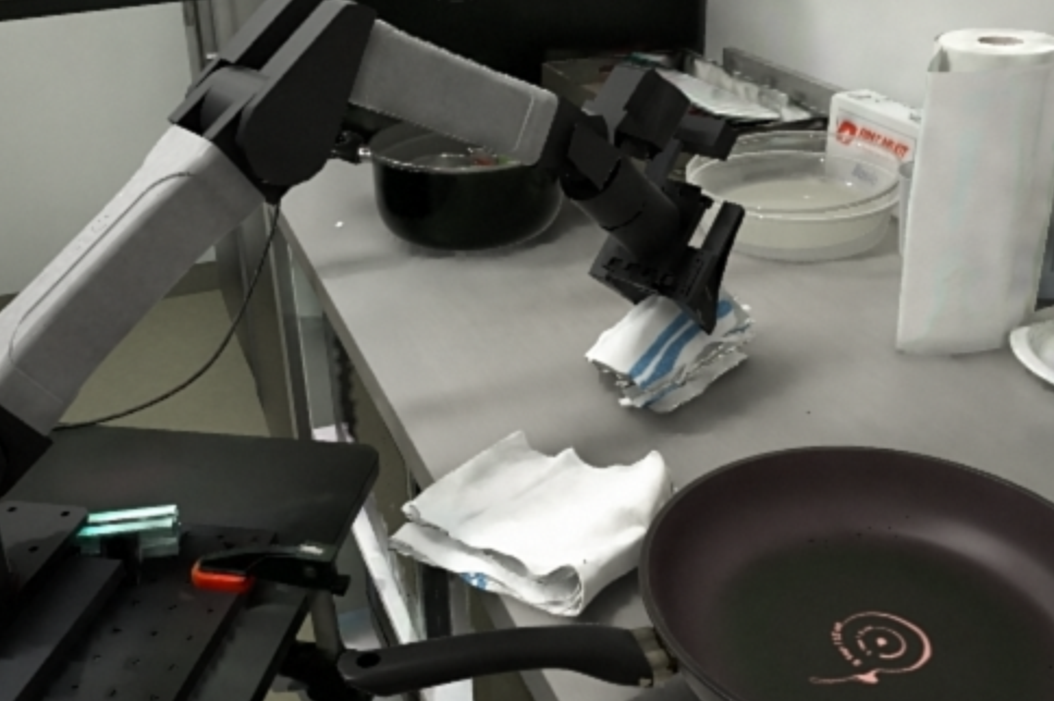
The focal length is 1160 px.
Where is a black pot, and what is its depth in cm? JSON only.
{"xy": [475, 212], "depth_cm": 136.9}
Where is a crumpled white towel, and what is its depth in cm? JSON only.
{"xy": [654, 351], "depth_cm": 103.2}
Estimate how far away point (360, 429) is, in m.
1.53
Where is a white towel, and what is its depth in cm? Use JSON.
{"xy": [543, 501], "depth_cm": 89.4}
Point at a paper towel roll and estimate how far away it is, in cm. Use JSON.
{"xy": [994, 238], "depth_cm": 108.8}
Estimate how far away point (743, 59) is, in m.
1.88
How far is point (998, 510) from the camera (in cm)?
82.9
